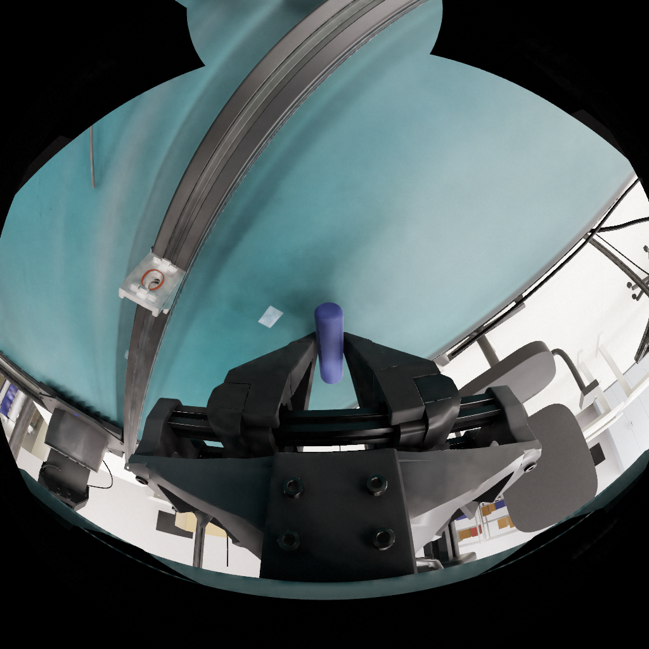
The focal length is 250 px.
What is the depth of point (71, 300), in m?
0.14
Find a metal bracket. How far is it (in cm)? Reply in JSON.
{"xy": [143, 295], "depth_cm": 7.7}
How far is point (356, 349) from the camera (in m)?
0.12
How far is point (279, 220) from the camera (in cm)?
12.3
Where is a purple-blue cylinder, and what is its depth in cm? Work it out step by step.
Pixel: (334, 328)
Edges: (317, 343), (343, 343)
Apparent span = 343 − 317 = 26 px
True span ≈ 1.5 cm
Distance = focal length × true span ÷ apparent span = 250 × 1.5 ÷ 26 = 14.4 cm
